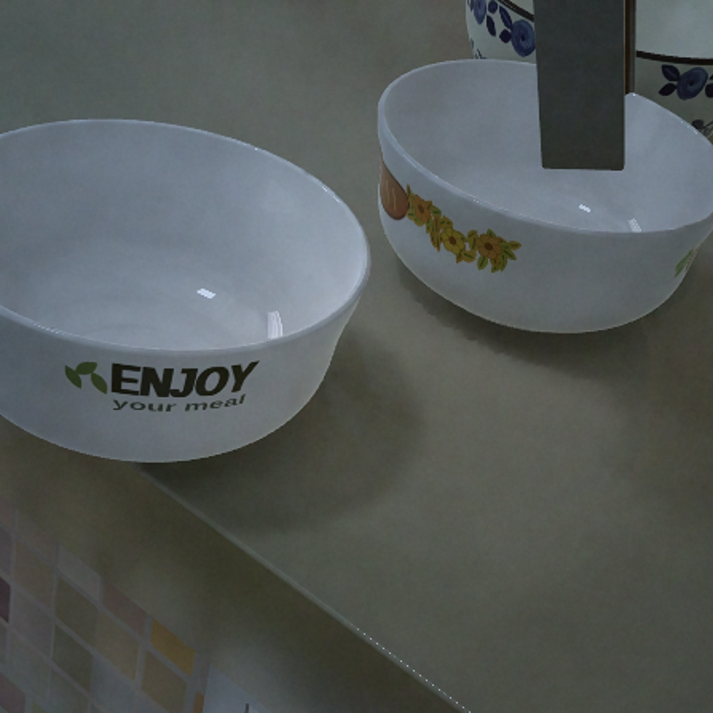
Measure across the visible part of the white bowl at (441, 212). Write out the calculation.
Physical span ~ 12.4 cm
Opposite edges: (379, 154), (699, 247)
Span in the image = sqrt((699 - 379)**2 + (247 - 154)**2) = 333 px
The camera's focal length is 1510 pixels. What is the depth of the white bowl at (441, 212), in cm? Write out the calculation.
Depth = focal length * physical span / span in the image = 1510 * 12.4 / 333 = 56.2 cm
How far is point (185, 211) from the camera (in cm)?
54.9
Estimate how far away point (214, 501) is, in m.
0.480
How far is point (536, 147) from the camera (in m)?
0.659
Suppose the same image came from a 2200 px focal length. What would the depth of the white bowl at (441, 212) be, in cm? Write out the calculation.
Depth = focal length * physical span / span in the image = 2200 * 12.4 / 333 = 81.9 cm
